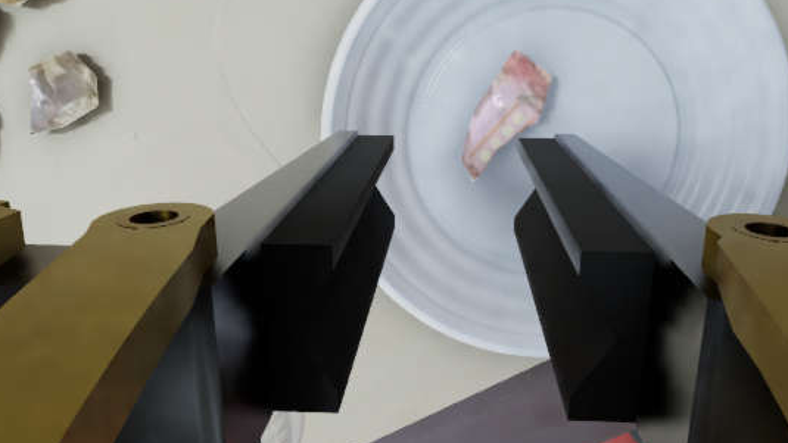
Question: lateral delta fingertips to the silver wrapped candy located at (55, 108)
Use a full sentence.
Answer: For the fingers to line up with the silver wrapped candy located at (55, 108), the hand should shift 0.114 m to the left.

Question: What's the distance from the claw tips to the spot at pixel (685, 199)? Reply in plain English.
Answer: Distance from the fingertips to the spot at pixel (685, 199): 0.088 m.

Question: Find the offset of the pink wrapped candy located at (513, 84) from the fingertip point, expressed in the gripper frame. Use a full sentence.
Answer: I can touch the pink wrapped candy located at (513, 84) with my fingertips by moving 0.016 m to the right, 0.017 m up and 0.046 m forward.

Question: Quick sanity check: is the spot at pixel (401, 100) closer than 0.03 m to the end effector tips?
Answer: no

Question: vertical offset of the silver wrapped candy located at (55, 108) from the tool axis in the gripper frame? Use a full sentence.
Answer: For the arm to point straight at the silver wrapped candy located at (55, 108), its up/down shift in the gripper's own frame is 0.009 m up.

Question: What's the remaining forward stroke to the silver wrapped candy located at (55, 108)? Use a full sentence.
Answer: In the pointing direction, the distance still to close between the jaws and the silver wrapped candy located at (55, 108) is 0.047 m.

